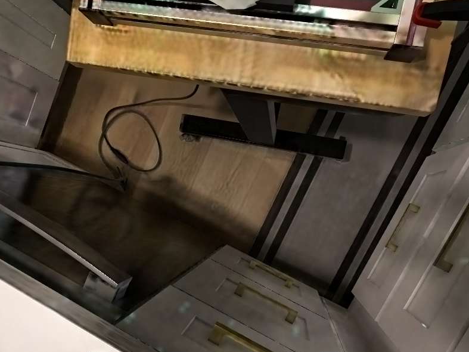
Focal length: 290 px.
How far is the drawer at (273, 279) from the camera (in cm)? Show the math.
Physical span ≈ 36.4 cm
Edge pixels: (218, 251), (322, 305)
Span in the image = √((322 - 218)² + (305 - 251)²) = 117 px
Depth = focal length × physical span / span in the image = 290 × 36.4 / 117 = 90.2 cm
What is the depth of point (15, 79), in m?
1.005
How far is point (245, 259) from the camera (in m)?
0.996
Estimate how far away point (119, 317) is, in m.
0.388
